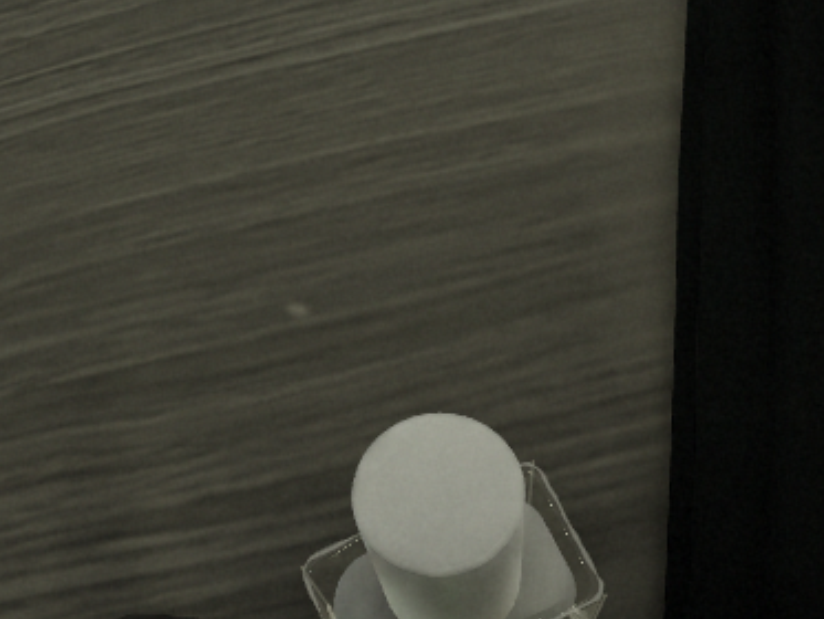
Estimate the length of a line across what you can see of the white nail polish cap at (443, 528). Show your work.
Actual size ≈ 1.5 cm
Opposite edges: (357, 528), (523, 528)
Size in the image = 523 - 357 = 166 px
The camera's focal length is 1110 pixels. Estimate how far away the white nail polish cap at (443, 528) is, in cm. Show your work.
Distance = focal length · actual size / size in the image = 1110 · 1.5 / 166 = 10.0 cm
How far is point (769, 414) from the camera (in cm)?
16.5
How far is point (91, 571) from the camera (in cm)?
16.1
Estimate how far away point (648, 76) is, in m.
0.201
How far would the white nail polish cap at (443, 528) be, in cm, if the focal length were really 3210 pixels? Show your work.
Distance = focal length · actual size / size in the image = 3210 · 1.5 / 166 = 29.0 cm
